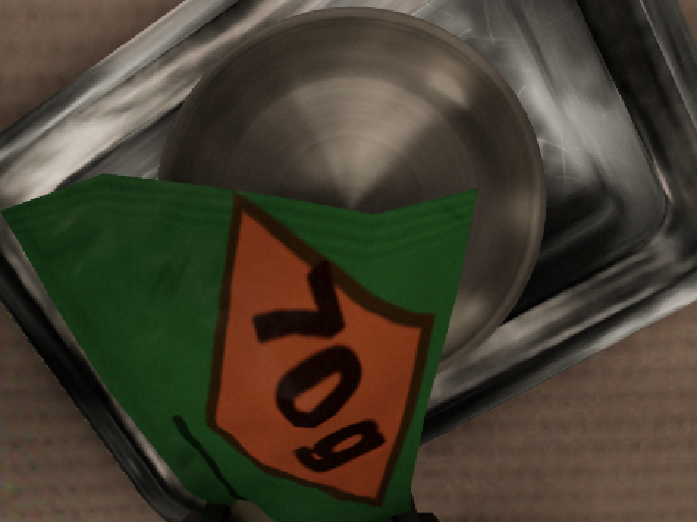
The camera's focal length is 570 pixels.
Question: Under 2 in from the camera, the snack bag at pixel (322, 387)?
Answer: No

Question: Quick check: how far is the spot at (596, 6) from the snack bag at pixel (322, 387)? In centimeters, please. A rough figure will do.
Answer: 17

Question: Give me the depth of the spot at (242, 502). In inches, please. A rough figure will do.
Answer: 5

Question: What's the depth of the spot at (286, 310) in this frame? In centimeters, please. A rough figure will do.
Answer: 12

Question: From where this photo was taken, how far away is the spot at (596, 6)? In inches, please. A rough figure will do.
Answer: 8

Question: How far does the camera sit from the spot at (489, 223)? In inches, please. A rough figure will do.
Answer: 9

